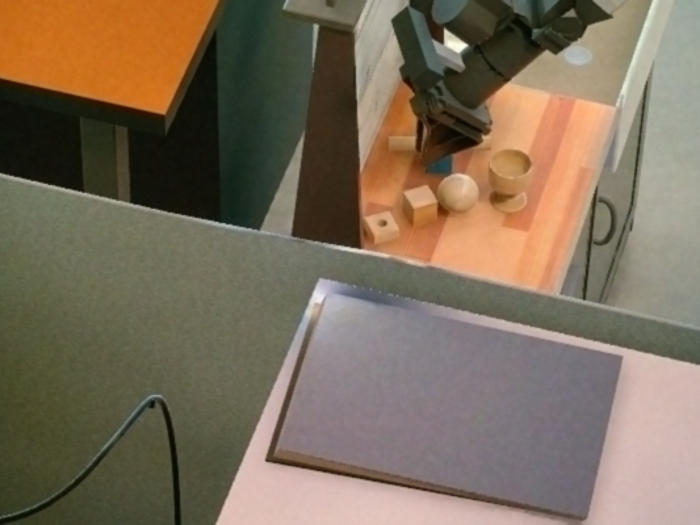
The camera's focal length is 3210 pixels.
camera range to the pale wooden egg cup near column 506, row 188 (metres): 3.5
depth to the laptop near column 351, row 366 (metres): 3.1
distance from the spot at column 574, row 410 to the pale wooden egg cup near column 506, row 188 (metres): 0.5
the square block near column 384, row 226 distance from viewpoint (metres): 3.5
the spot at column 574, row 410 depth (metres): 3.1
